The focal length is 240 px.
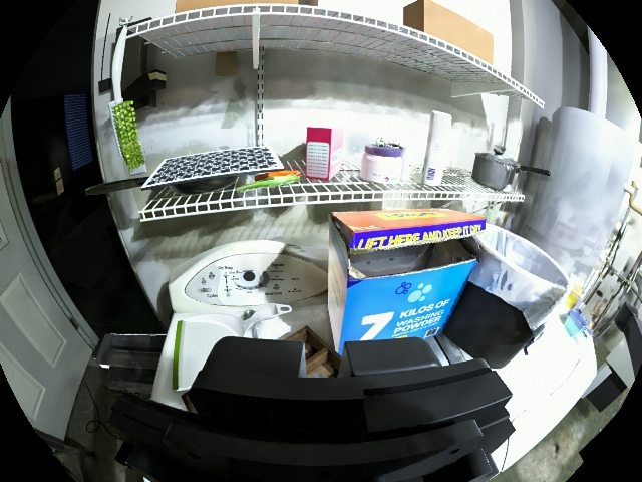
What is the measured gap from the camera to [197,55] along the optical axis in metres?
0.492

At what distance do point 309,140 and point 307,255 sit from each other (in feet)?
0.925

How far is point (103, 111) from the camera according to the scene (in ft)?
1.530

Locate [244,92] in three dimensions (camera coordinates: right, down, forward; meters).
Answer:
(-0.236, -0.454, 0.602)

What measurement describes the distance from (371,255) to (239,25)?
0.612m

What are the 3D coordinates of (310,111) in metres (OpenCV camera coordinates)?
(-0.034, -0.416, 0.686)

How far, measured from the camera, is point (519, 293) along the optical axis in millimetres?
322

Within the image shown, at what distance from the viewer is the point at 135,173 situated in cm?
61.1

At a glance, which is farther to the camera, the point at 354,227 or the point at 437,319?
the point at 437,319

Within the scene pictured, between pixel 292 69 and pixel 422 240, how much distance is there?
2.098 ft

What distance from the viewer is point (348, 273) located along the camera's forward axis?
0.337m

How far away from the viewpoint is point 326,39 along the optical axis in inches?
18.66

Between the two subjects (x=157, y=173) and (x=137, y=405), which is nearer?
(x=137, y=405)

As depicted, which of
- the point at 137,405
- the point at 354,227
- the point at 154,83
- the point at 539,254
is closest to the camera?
the point at 137,405

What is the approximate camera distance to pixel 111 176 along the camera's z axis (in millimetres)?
586

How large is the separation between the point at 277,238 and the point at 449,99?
3.001 feet

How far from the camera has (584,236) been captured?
2.116 ft
